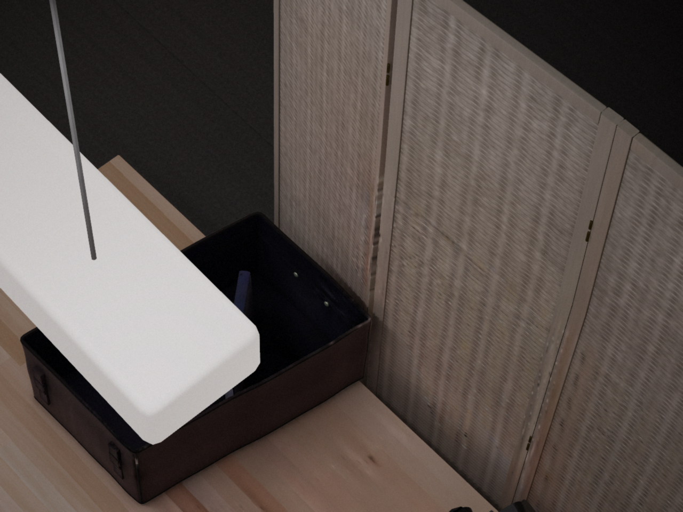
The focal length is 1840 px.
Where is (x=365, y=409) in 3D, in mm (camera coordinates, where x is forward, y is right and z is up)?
(3195, 41, -267)

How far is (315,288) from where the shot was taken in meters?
3.17

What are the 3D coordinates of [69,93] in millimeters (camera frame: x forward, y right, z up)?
(1102, -163, 97)

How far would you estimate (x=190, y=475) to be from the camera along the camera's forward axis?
3112mm

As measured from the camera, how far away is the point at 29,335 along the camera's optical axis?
9.958 ft

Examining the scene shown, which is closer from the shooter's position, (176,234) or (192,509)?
(192,509)

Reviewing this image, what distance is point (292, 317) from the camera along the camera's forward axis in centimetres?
327.5

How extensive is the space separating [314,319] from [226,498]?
0.36 m

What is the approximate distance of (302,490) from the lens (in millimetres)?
3107

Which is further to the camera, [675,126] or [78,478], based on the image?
[675,126]

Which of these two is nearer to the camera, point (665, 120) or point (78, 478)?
point (78, 478)

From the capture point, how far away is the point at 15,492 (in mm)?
3093

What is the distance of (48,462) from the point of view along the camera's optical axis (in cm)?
312.5

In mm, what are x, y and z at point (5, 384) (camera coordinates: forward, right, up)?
(3205, -586, -224)

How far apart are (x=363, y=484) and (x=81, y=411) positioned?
494mm

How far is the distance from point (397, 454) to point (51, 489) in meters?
0.59

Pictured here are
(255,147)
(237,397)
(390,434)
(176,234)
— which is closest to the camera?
(237,397)

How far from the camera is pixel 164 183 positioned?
440.0 cm

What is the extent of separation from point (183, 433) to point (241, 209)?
144.9 centimetres

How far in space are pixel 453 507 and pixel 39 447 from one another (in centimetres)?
71.1

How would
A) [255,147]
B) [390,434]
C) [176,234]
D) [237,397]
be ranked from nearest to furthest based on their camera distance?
1. [237,397]
2. [390,434]
3. [176,234]
4. [255,147]

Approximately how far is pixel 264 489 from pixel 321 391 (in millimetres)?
195

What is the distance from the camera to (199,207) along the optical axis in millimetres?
4365
